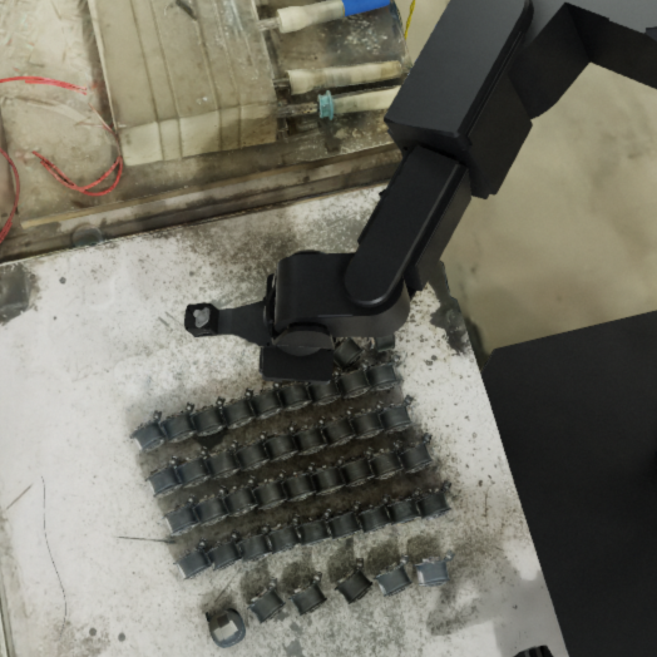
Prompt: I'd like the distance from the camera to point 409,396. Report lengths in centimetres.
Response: 115 cm.

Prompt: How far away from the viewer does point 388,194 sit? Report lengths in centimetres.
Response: 95 cm.

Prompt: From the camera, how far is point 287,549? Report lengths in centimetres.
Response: 111 cm.

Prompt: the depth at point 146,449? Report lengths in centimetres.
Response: 113 cm.

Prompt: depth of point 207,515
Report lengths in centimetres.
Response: 111 cm.

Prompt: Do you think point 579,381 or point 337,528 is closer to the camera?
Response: Point 337,528.

